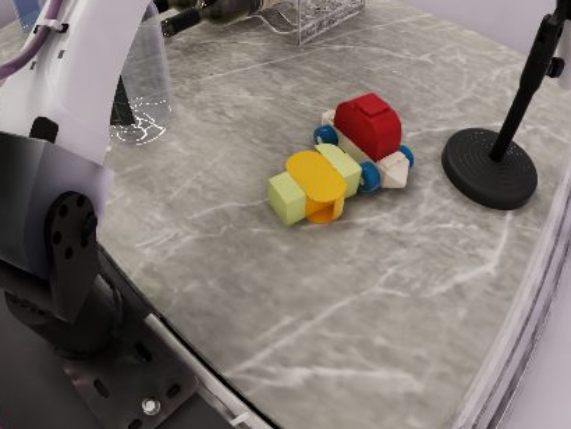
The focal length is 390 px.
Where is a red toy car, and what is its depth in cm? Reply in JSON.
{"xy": [389, 167], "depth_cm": 35.1}
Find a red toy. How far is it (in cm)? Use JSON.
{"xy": [372, 126], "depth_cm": 33.6}
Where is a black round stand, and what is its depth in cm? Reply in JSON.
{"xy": [500, 167], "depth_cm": 37.2}
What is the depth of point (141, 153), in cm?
39.6
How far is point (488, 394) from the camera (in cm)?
25.9
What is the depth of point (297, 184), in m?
0.33
